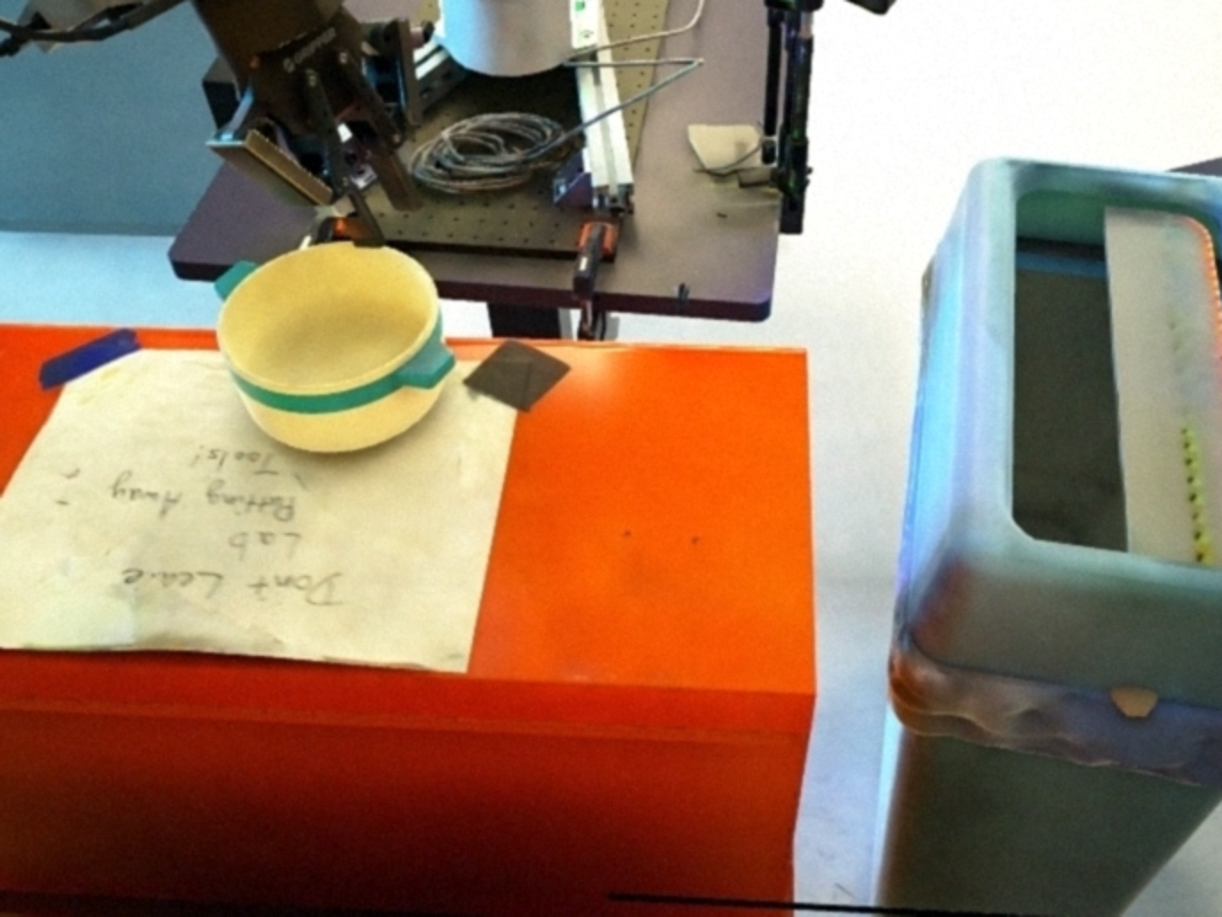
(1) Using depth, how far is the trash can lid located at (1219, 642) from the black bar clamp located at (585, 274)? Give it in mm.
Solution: Approximately 603 millimeters.
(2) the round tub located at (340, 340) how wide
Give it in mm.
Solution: Approximately 118 millimeters.
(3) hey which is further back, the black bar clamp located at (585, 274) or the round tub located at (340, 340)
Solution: The black bar clamp.
